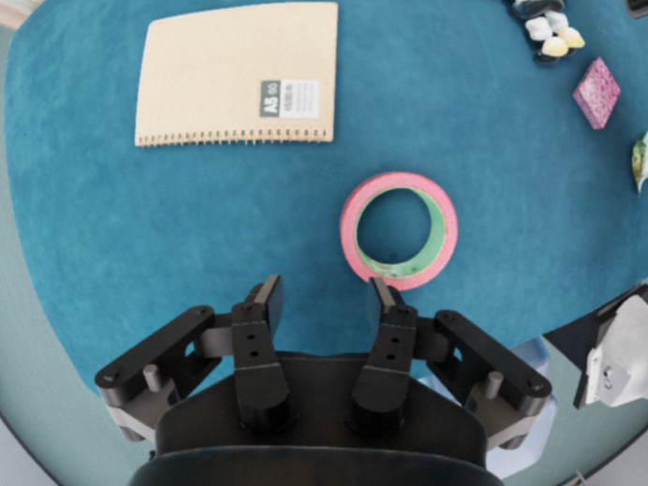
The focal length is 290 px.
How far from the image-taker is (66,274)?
0.990 ft

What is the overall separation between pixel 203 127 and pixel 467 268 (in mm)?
306

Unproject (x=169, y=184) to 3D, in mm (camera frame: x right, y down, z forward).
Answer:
(-162, -60, 269)

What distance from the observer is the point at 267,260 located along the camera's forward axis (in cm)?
28.6

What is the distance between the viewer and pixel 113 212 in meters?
0.278

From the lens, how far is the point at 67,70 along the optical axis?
0.232 m

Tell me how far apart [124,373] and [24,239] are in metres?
0.483

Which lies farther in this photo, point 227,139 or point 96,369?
point 96,369

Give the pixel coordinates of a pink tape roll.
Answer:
(445,230)

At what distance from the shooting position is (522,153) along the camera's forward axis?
0.252 metres

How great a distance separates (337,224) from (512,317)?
0.247 m

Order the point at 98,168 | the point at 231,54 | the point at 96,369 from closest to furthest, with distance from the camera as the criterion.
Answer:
1. the point at 231,54
2. the point at 98,168
3. the point at 96,369

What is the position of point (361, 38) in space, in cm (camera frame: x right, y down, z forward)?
(3.6, -19.7, 23.1)

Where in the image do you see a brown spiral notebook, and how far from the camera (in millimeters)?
(255, 78), 239 millimeters

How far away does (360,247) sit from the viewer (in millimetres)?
281

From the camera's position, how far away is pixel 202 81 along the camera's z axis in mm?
239

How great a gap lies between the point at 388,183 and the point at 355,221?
4.2cm

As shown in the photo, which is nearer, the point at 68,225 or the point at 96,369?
the point at 68,225

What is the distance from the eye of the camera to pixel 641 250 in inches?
10.71
